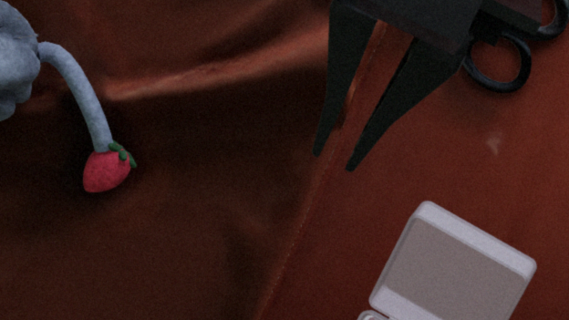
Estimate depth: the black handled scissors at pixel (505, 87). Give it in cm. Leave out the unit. 100.0
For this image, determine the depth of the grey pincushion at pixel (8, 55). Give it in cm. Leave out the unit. 98.1
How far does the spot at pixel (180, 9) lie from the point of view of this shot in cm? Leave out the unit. 103.1
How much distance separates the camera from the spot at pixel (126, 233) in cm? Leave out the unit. 102.9
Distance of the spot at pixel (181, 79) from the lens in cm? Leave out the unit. 101.4
